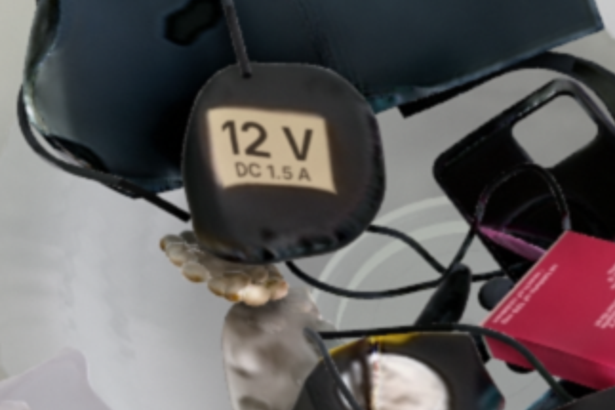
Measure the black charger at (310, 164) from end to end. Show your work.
Physical size: about 8.6 cm
Edge pixels: (182, 164), (384, 164)
Size in pixels = 384 - 182 = 202 px
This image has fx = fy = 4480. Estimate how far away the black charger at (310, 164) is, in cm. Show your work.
Depth = focal length * physical size / size in pixels = 4480 * 8.6 / 202 = 190.7 cm
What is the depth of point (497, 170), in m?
1.911
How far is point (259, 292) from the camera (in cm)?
185.6
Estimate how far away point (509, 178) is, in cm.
190.8
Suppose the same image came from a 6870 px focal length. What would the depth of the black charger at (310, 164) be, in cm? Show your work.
Depth = focal length * physical size / size in pixels = 6870 * 8.6 / 202 = 292.5 cm
